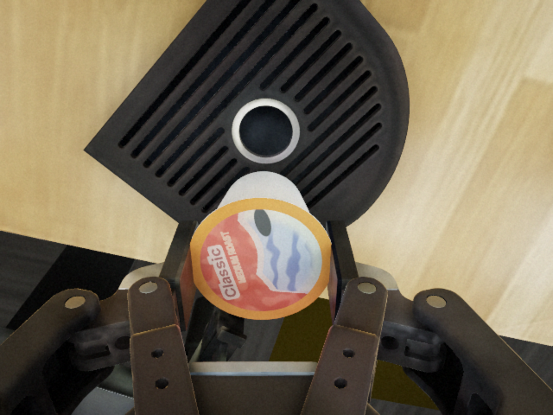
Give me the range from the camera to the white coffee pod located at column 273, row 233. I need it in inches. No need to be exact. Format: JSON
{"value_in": 6}
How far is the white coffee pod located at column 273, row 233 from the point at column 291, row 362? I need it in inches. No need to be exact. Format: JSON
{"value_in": 2}
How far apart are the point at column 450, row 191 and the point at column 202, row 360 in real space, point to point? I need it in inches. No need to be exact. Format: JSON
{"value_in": 9}
